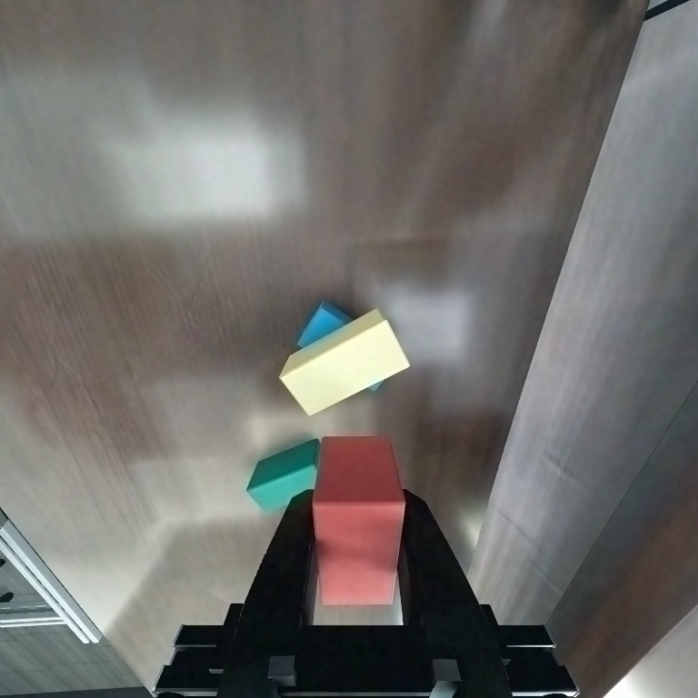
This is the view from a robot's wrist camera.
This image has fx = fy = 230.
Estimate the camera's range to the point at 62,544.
23.5 centimetres.
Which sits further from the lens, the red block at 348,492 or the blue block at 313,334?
The blue block is further away.
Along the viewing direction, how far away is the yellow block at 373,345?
About 11.1 centimetres from the camera.
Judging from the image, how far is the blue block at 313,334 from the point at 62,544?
It comes to 35.9 centimetres.
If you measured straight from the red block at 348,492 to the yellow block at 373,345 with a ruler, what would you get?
They're about 6.2 centimetres apart.
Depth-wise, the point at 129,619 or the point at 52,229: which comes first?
The nearer one is the point at 52,229.
